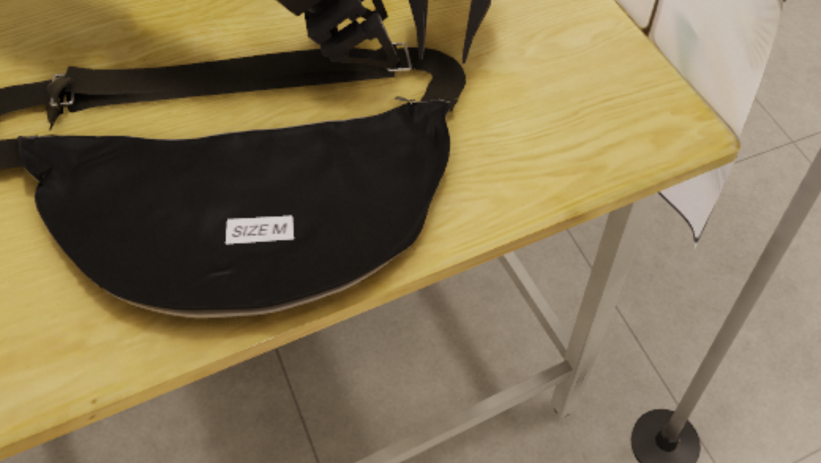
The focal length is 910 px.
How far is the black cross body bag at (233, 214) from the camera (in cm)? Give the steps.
Real span ≈ 34.6 cm
Endpoints: (50, 234), (434, 194)
Span in pixels = √((434 − 50)² + (234 − 194)²) = 386 px
Depth = focal length × real span ÷ span in pixels = 910 × 34.6 ÷ 386 = 81.6 cm
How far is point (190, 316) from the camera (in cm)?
79.0
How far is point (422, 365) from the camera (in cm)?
160.4
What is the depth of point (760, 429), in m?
1.61
